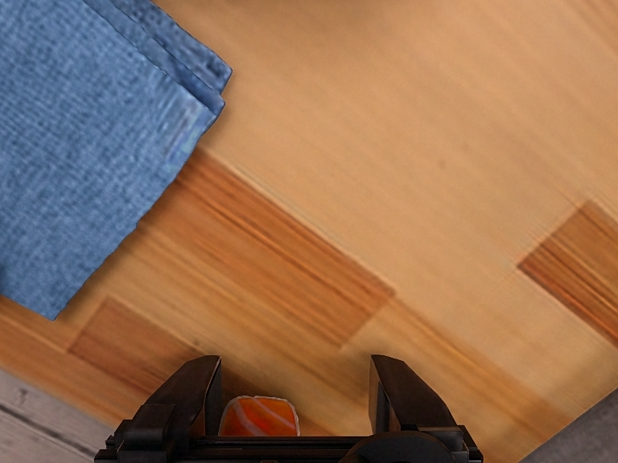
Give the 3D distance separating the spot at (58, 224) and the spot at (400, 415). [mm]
113 mm.
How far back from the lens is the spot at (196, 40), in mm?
132 mm.
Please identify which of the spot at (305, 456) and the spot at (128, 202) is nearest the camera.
The spot at (305, 456).
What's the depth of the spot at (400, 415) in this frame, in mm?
129 mm.
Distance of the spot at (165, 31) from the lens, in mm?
130 mm.
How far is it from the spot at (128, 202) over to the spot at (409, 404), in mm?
99 mm.
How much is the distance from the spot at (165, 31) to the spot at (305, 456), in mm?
116 mm.
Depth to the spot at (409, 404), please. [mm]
135 mm.
